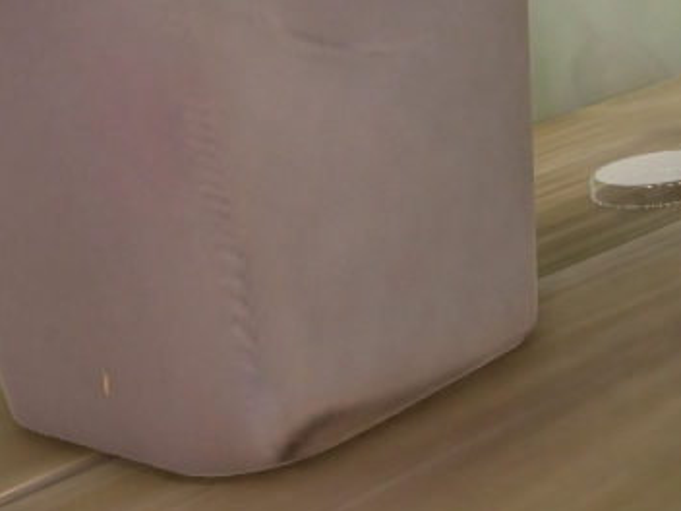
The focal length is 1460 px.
Prompt: Judging by depth only, is the spot at pixel x=471, y=326 nearer to the viewer than the jar lid near x=637, y=188?
Response: yep

Prompt: What's the range from the camera to the spot at pixel x=269, y=105? Reply in plain English.
Response: Roughly 0.44 m.

Prompt: Camera-to-spot at pixel x=461, y=248 range? Reply in plain English.
Response: 0.51 m.

